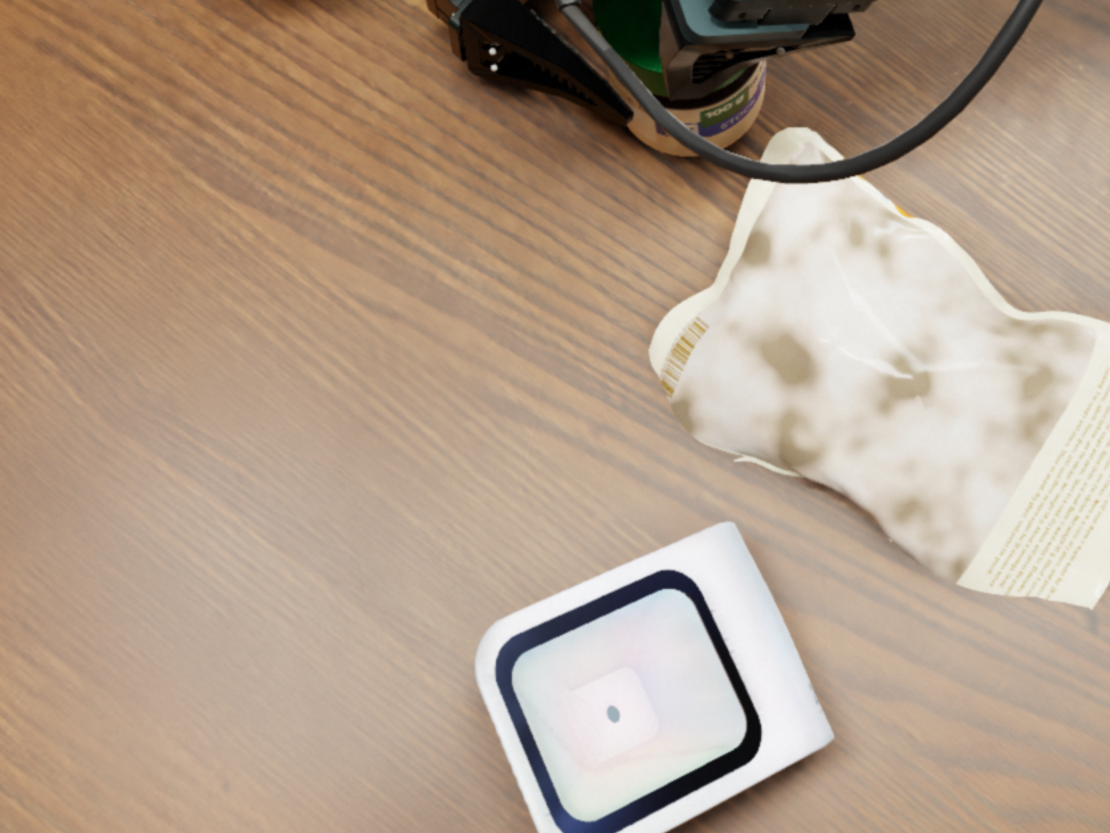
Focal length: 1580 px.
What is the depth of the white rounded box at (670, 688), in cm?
58.6
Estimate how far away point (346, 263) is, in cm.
67.7
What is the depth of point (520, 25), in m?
0.636
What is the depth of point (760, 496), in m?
0.650
